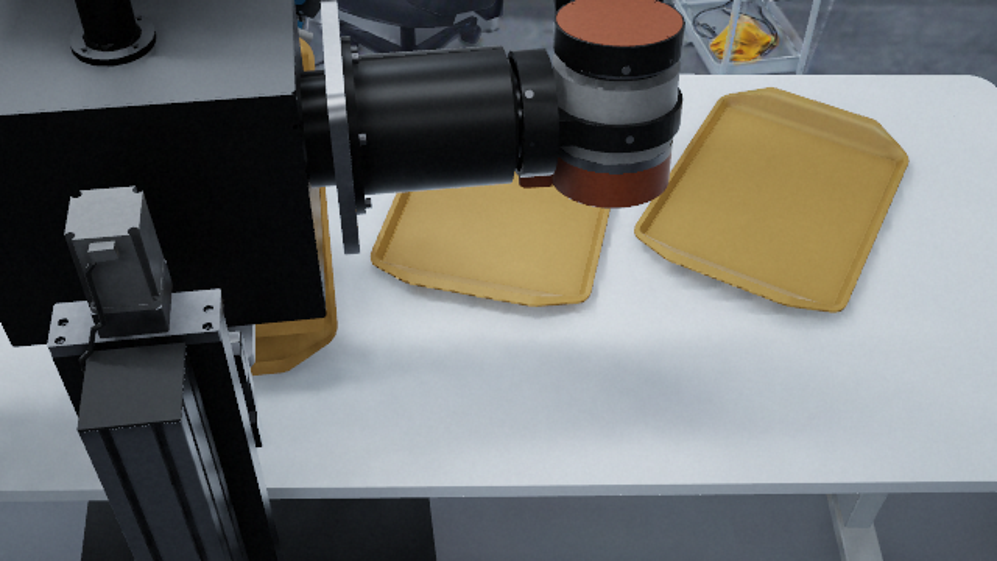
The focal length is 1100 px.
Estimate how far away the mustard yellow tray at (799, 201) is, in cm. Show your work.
Physical size ≈ 31.1 cm
Opposite edges: (684, 152), (876, 236)
Size in pixels = √((876 - 684)² + (236 - 152)²) = 210 px
Distance = focal length · physical size / size in pixels = 1100 · 31.1 / 210 = 162.9 cm
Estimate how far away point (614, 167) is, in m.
1.046
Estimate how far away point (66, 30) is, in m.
0.952
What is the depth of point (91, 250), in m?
0.829
